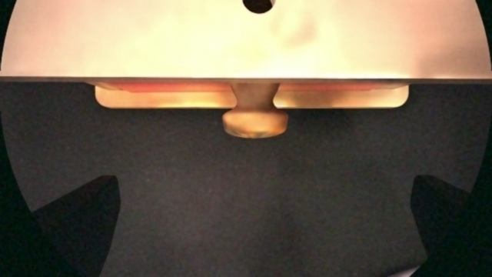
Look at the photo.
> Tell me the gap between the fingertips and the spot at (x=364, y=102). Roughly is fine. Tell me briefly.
About 10cm.
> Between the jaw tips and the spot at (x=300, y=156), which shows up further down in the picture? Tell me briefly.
The jaw tips are further down in the picture.
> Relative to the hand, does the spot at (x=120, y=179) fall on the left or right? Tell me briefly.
Left, judging by the image.
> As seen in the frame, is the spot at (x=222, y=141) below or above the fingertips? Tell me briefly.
In the frame, the spot at (x=222, y=141) is above the fingertips.
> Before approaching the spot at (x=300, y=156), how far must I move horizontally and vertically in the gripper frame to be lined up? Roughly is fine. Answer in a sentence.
Move 2cm right and 3cm down.
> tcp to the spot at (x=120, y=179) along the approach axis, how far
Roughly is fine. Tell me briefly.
8cm ahead.
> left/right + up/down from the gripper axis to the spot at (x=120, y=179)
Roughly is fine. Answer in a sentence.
You'd move 7cm left and 4cm down.
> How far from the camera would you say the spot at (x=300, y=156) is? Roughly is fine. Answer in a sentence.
The depth is 22cm.
